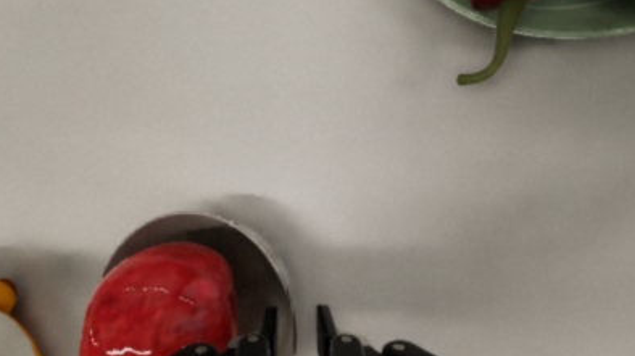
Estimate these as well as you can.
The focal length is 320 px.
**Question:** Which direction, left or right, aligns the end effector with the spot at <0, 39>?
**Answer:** Left.

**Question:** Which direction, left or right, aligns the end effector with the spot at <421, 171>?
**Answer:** Right.

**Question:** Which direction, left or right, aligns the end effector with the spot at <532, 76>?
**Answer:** Right.

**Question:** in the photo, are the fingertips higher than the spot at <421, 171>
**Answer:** No.

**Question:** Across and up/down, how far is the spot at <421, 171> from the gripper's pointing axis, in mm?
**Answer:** Right: 77 millimeters, up: 80 millimeters.

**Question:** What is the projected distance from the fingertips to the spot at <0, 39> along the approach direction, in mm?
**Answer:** 109 millimeters.

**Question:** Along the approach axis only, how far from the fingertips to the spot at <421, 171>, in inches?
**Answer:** 0.8 inches.

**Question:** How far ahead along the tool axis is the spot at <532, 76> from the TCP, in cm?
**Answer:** 0.7 centimeters.

